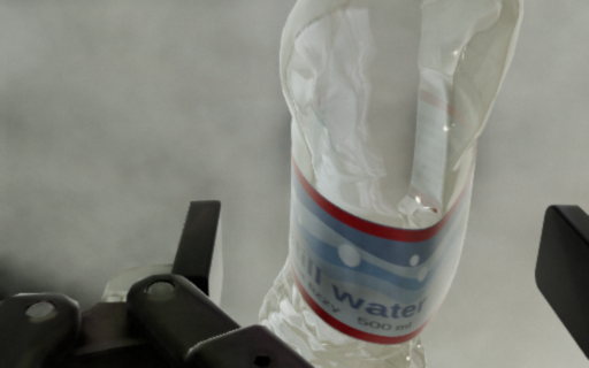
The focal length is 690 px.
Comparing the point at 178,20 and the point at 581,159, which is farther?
the point at 581,159

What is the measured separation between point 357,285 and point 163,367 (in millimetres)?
43

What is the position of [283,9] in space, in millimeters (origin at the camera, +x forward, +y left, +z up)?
(165, 3, 42)

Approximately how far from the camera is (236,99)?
0.182 meters

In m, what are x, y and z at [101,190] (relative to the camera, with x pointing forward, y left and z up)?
(0.200, 0.056, -0.002)

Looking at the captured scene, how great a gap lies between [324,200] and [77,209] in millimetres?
102

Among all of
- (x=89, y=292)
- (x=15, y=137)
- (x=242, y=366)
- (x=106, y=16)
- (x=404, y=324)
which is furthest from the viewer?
(x=89, y=292)

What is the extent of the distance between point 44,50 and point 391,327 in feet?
0.350

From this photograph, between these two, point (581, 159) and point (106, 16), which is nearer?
point (106, 16)

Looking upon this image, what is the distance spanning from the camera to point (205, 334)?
0.102 meters

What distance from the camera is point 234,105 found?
18.3 cm

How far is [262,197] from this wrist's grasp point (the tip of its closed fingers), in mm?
45

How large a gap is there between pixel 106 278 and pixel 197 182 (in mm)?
53

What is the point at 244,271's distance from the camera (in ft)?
0.743

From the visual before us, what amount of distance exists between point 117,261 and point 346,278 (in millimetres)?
106

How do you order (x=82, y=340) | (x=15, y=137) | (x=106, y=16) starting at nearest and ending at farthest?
(x=82, y=340) < (x=106, y=16) < (x=15, y=137)

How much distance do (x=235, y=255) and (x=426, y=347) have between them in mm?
88

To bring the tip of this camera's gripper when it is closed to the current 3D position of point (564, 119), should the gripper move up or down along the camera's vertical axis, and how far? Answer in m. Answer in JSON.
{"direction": "up", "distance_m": 0.028}

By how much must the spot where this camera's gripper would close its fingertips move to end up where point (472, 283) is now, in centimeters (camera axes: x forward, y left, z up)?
(6.4, -4.1, -2.4)

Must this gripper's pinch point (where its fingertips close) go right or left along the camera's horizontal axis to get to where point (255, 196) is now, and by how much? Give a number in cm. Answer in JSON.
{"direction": "left", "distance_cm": 3.2}

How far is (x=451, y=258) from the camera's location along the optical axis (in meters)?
0.147

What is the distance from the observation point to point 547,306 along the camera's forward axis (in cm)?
24.6

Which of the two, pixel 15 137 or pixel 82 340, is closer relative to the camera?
pixel 82 340

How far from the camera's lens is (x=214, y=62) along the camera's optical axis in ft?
0.571

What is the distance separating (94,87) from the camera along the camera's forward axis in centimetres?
17.7

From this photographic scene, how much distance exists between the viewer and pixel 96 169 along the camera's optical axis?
0.195m

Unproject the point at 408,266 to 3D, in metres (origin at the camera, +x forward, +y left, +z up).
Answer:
(0.129, -0.021, -0.015)
